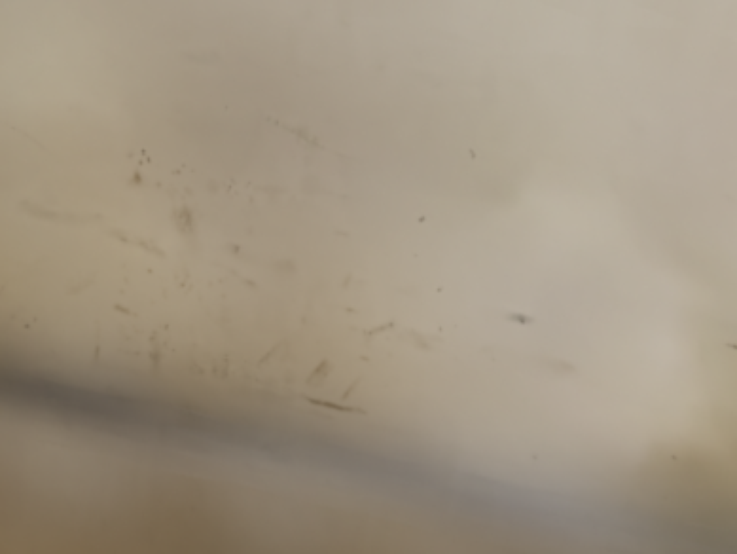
the surface at <588, 334> camera distance (cm): 87.5
camera depth of the surface at <722, 336> (cm): 85.2
the surface at <254, 532> depth (from camera) (cm): 104.1
depth margin the surface at <80, 370> over the surface at <131, 29> (cm): 16.3
